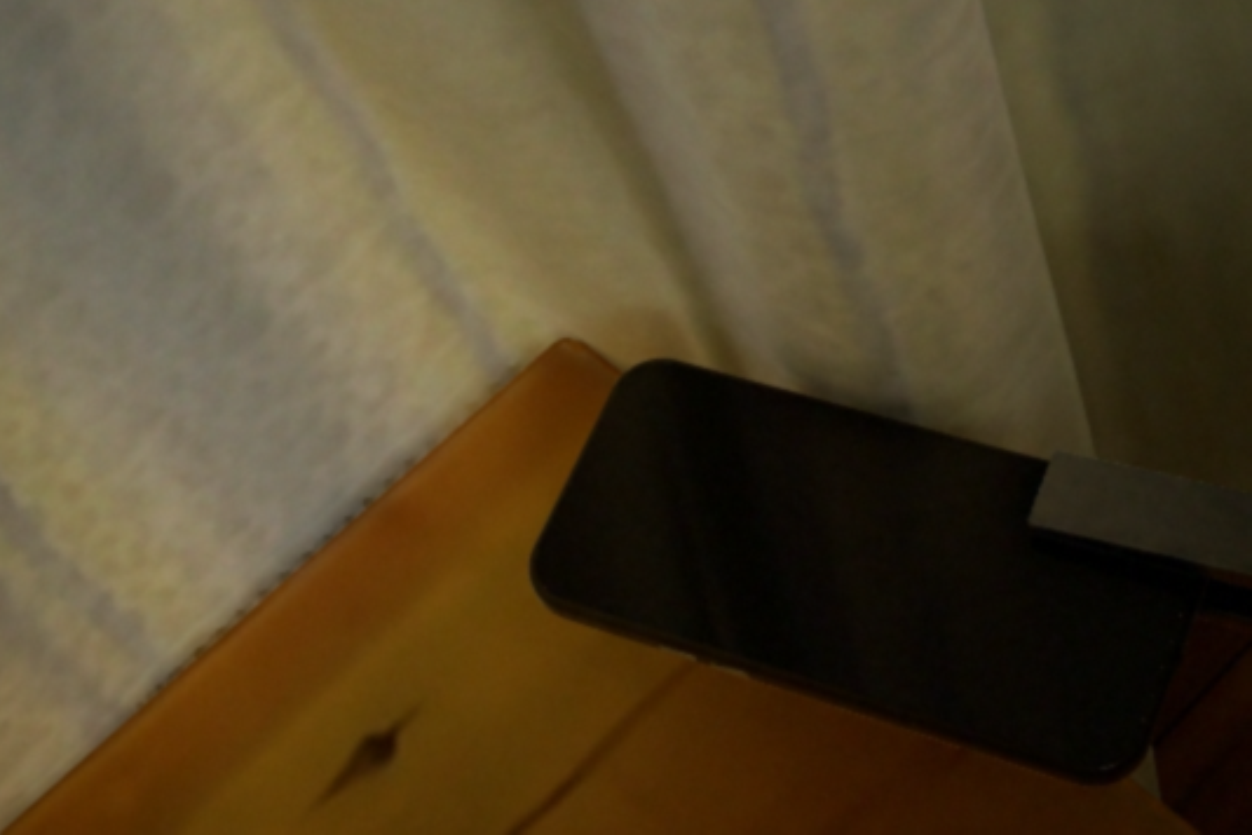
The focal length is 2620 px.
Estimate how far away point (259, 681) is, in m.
0.812
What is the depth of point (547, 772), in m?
0.770
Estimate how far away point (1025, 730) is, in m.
0.637
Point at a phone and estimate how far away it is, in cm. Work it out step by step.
Pixel: (859, 545)
Opposite edges: (574, 465), (1181, 661)
Span in the image = √((1181 − 574)² + (661 − 465)²) = 638 px
Real span ≈ 16.7 cm
Depth = focal length × real span ÷ span in the image = 2620 × 16.7 ÷ 638 = 68.6 cm
